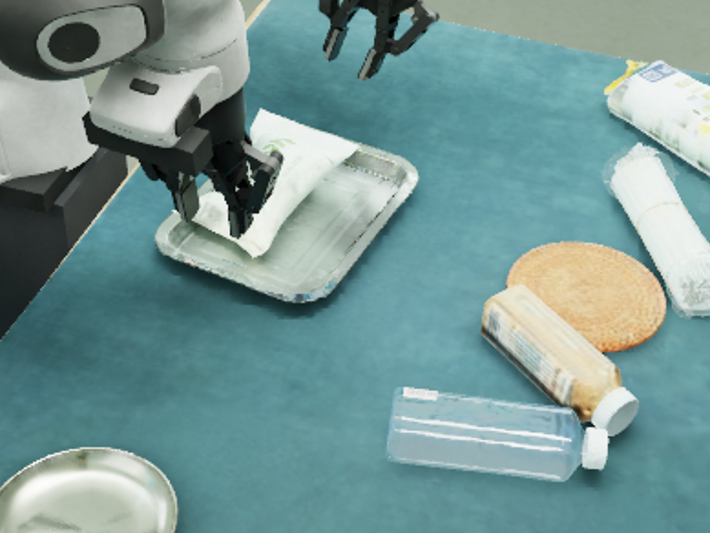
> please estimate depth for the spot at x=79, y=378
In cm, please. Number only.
99.6
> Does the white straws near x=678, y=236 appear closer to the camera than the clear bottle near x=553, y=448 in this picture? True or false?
False
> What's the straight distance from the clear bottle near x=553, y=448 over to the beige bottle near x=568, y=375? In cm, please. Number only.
8.3
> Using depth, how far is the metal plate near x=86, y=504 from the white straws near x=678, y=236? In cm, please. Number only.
59.2
